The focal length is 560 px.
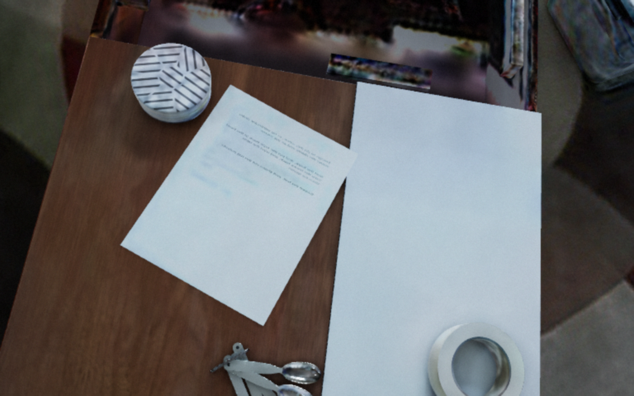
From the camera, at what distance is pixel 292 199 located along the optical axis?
781 mm

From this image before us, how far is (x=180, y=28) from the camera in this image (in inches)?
40.79

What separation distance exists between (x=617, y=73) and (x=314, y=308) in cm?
106.2

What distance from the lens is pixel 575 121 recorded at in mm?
1358

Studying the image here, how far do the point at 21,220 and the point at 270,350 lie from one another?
67.8 cm

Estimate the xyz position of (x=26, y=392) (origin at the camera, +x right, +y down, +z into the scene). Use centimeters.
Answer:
(-34.8, 23.3, 66.7)

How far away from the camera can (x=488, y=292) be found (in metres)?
0.779

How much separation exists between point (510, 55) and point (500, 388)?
0.530 metres

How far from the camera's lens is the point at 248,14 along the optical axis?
1.065 meters

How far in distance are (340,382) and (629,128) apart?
1.069 m

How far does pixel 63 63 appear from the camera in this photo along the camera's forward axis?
122.4 centimetres

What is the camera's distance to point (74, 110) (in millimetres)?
776

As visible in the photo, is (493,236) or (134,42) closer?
(493,236)

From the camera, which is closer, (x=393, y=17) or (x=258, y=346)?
(x=258, y=346)

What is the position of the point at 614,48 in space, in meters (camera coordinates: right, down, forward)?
(0.671, -0.338, 1.259)

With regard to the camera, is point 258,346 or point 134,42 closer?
point 258,346

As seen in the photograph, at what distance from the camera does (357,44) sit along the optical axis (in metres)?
1.080
